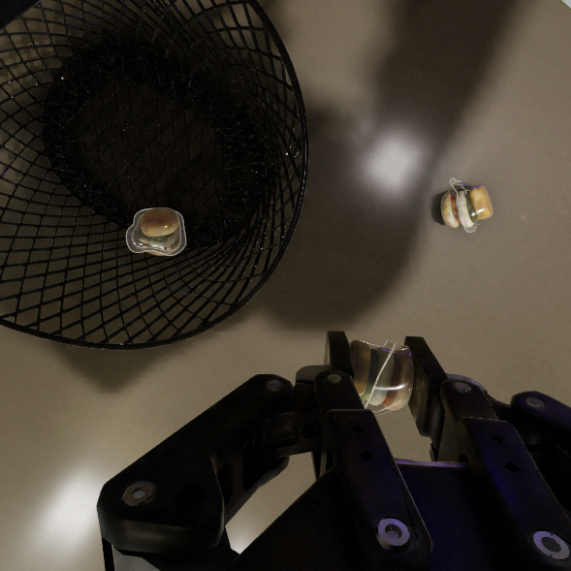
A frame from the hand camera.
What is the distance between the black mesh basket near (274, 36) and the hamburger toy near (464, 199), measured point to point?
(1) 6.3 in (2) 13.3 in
1
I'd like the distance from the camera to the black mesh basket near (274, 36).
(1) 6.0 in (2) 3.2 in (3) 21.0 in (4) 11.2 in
1
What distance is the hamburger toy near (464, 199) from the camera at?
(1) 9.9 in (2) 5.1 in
1
